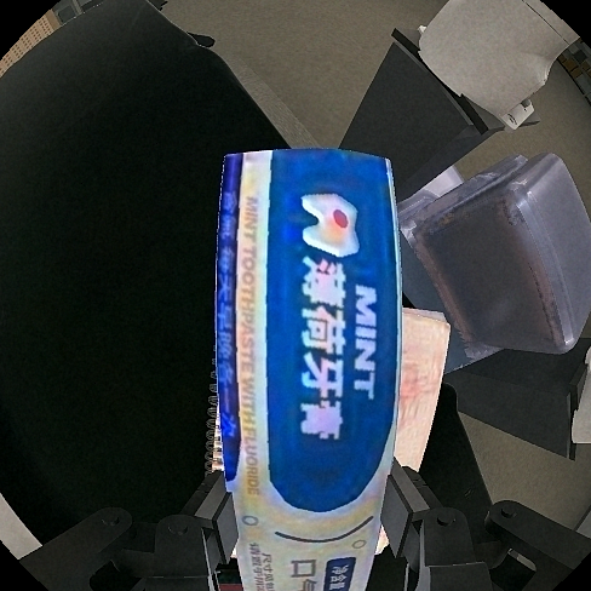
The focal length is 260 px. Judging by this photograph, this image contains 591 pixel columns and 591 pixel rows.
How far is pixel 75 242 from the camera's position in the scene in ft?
0.47

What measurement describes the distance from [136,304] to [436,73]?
1.162 feet

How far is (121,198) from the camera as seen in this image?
0.15 m

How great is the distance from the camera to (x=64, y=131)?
5.65 inches

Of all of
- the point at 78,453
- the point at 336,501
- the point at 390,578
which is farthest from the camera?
the point at 390,578

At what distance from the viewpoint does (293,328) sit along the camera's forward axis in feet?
0.23

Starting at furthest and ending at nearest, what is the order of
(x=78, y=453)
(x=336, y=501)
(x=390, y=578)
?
(x=390, y=578)
(x=78, y=453)
(x=336, y=501)

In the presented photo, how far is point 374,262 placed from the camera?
0.07 m

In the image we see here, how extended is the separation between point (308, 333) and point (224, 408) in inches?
1.22

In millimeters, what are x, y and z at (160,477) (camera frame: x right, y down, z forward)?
(-96, 128, 139)

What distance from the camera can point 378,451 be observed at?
0.07 meters

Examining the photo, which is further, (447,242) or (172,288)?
(447,242)

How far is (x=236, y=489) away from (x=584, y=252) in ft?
1.29

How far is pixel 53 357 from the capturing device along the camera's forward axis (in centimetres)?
13.4

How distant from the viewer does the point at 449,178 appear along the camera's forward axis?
0.59m

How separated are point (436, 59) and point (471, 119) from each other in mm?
77

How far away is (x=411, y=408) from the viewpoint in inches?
6.11

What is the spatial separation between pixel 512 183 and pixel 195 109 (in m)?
0.28

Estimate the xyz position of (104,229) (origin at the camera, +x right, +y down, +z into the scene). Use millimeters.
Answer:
(-132, -46, 146)

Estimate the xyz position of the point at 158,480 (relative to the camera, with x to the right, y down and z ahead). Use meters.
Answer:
(-0.099, 0.131, 0.138)

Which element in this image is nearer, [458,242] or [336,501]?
[336,501]

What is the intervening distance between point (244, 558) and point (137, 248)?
175mm

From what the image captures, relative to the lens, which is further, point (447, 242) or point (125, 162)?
point (447, 242)
